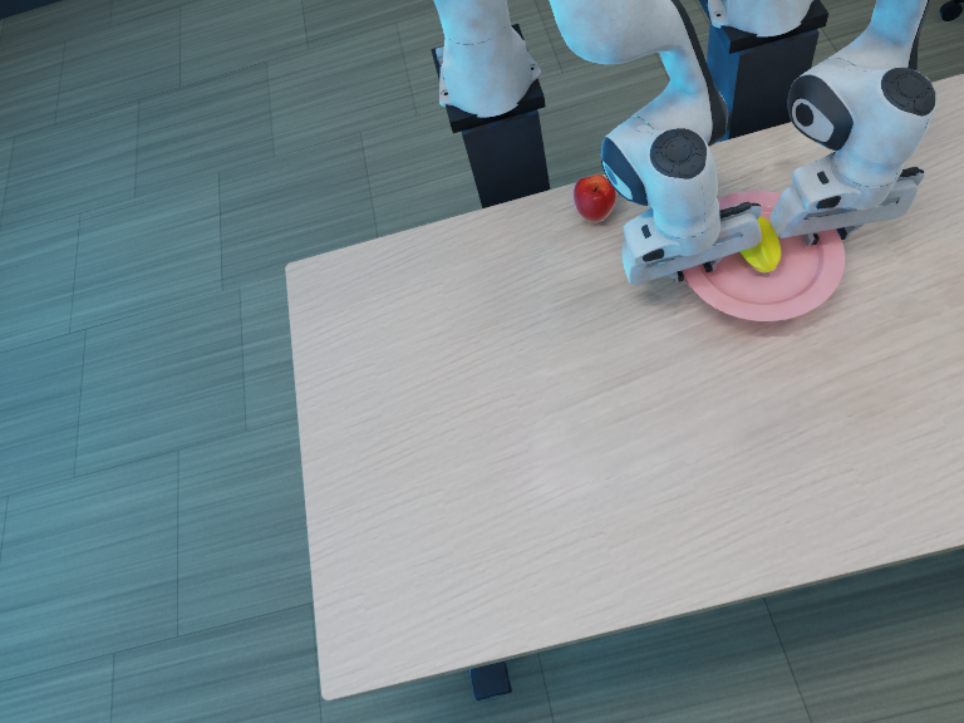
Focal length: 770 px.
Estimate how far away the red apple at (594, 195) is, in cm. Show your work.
Real span ≈ 8.0 cm
Opposite edges: (594, 174), (594, 222)
Apparent span = 222 − 174 = 48 px
Distance from the camera = focal length × real span ÷ apparent span = 770 × 8.0 ÷ 48 = 128.3 cm
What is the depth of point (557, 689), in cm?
163.3
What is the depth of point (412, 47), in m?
2.722
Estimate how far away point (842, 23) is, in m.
2.403
